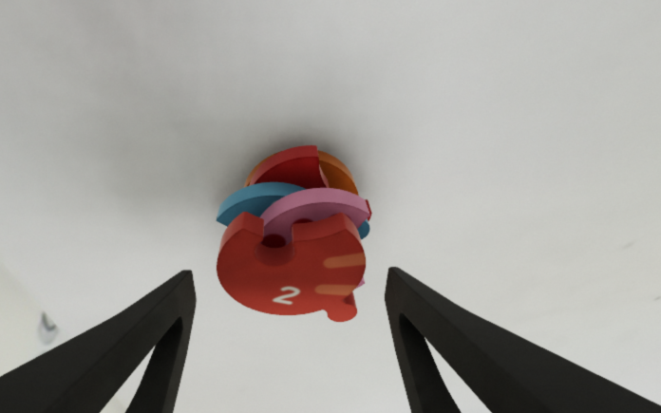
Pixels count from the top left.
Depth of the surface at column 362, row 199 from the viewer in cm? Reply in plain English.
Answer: Depth: 11.9 cm.
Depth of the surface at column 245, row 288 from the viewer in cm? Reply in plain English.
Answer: Depth: 11.6 cm.
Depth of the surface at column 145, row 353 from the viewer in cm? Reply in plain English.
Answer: Depth: 7.5 cm.
